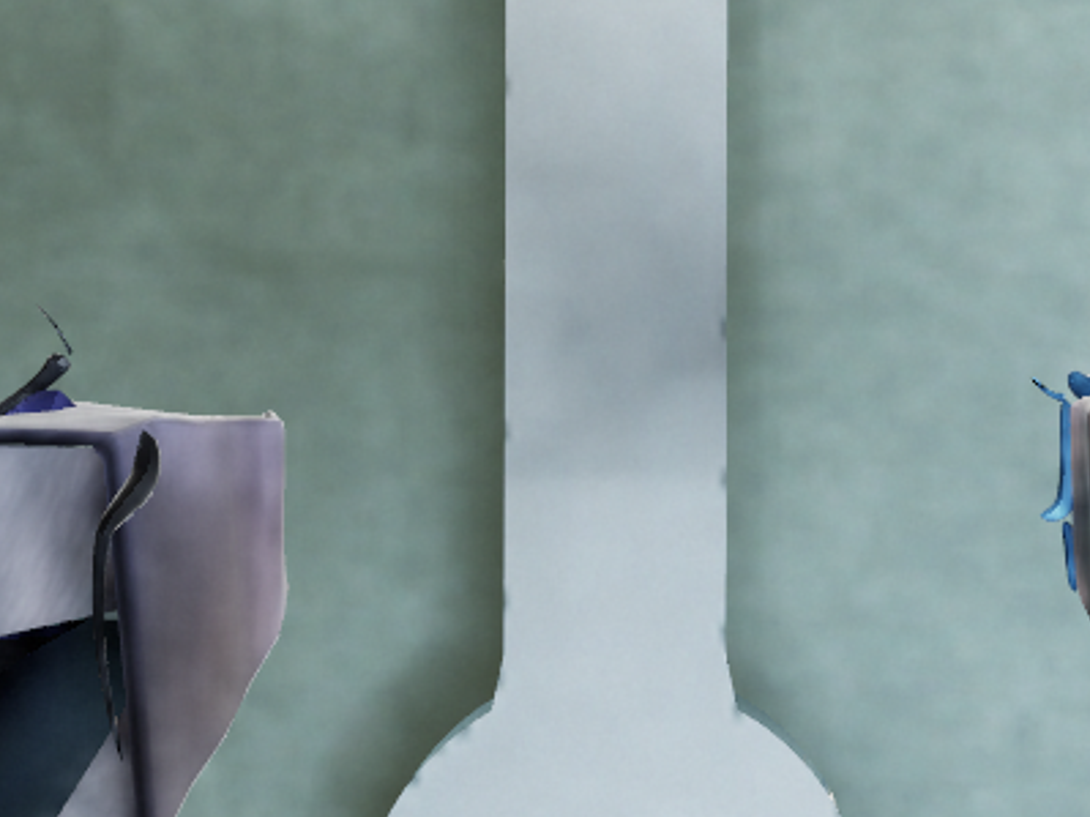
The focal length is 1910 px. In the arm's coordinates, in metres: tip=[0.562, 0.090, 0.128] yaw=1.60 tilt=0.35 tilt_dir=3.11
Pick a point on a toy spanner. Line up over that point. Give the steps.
Toy spanner: pixel (621, 110)
Spot straight below the gripper: (671, 451)
Error right in the picture ≈ -0.004 m
Error up in the picture ≈ 0.029 m
Picture right, in the arm's axes = (cos(yaw), sin(yaw)) = (cos(1.60), sin(1.60)) = (-0.029, 1.000)
Picture up, in the arm's axes = (-sin(yaw), cos(yaw)) = (-1.000, -0.029)
Move = error right · picture right + error up · picture up = -0.004 · (-0.029, 1.000) + 0.029 · (-1.000, -0.029) = (-0.029, -0.005) m
New position = tip + move = (0.562, 0.090) + (-0.029, -0.005) = (0.533, 0.085) m
Distance to move = √((-0.029)² + (-0.005)²) = 0.029 m
Lined up before the move (within 0.02 m)? 0.029 ≥ 0.02, so no
